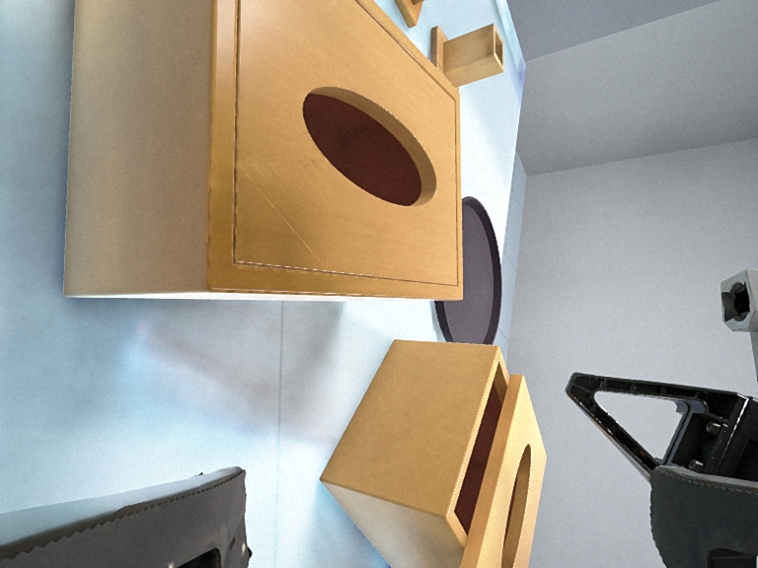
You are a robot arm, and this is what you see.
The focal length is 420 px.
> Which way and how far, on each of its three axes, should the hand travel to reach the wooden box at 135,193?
3.3 inches to the left; 2.5 inches up; 2.0 inches forward
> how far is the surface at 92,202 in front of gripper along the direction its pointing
roughly 2.7 inches
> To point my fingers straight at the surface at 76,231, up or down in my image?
up
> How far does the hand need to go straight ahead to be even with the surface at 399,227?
roughly 4.3 inches
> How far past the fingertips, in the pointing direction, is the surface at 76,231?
roughly 2.9 inches
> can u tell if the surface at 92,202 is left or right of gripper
left
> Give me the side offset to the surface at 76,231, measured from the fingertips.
4.5 inches to the left
